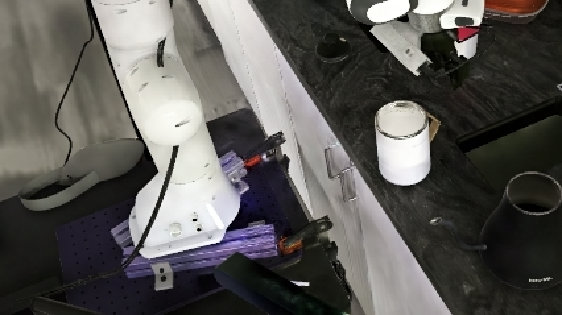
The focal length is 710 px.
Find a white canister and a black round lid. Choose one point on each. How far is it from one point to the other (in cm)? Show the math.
White canister: pixel (408, 120), depth ≈ 129.0 cm
Black round lid: pixel (333, 54), depth ≈ 155.4 cm
Gap in the image plane ≈ 19.0 cm
Depth gap = 155.4 - 129.0 = 26.4 cm
Straight-line distance = sqrt(gap in the image plane^2 + depth gap^2) = sqrt(19.0^2 + 26.4^2) = 32.5 cm
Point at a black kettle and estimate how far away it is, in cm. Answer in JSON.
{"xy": [519, 248], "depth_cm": 106.7}
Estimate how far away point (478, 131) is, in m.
1.36
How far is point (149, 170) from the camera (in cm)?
160.2
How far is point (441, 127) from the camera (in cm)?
138.0
